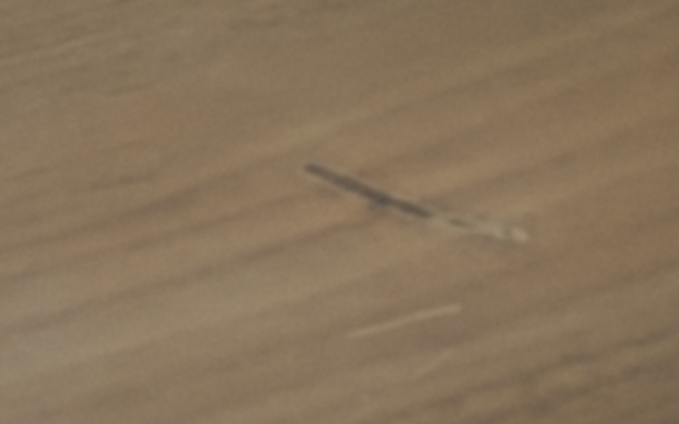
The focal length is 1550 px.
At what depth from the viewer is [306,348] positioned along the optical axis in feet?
0.800

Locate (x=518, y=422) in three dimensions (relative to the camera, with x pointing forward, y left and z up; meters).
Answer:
(0.242, -0.028, -0.033)

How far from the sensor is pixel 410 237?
0.831 feet

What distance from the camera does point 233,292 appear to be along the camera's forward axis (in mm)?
247

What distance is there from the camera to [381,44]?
0.268 m

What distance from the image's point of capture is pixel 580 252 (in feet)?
0.835

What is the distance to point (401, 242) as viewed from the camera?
0.253 meters

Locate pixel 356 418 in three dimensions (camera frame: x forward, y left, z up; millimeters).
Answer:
(240, -3, -32)

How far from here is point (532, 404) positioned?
243 mm

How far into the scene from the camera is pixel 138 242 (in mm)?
249

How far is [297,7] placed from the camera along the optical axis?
10.62 inches
